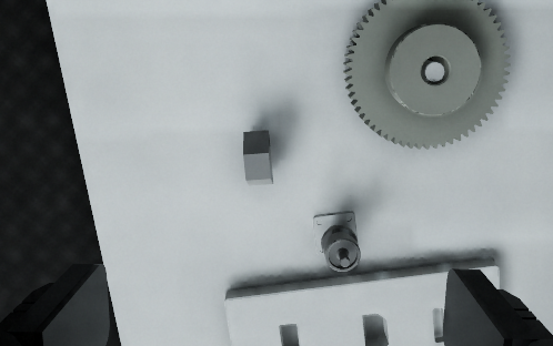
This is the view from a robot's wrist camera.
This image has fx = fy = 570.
Would you say the gray stepped cylinder @ 332,240 lies more than 5 in from where the camera is? -> yep
Estimate how far from the lens the gray short peg @ 257,165 is. (in inches) Tell me briefly. -> Somewhere near 8.2 in.
Tell me the distance from the viewpoint to the large gray gear @ 423,16. (in inches) Answer in a sentence. -> It's 8.3 in away.
I'd like to know the distance between the gray stepped cylinder @ 332,240 and the gray short peg @ 257,165. (in inches) Tell me briefly. -> Best guess: 1.6 in.
Need depth of the point at 434,195 from the camera. (in inches) Answer in a sentence. -> It's 9.4 in away.
Work out how far the point at 501,41 is from the camera's viewpoint. (in inches) Answer in a sentence. -> I'd estimate 8.4 in.
distance the point at 501,41 and the large gray gear @ 423,16
(in inches) Answer in a sentence. -> I get 1.2 in.
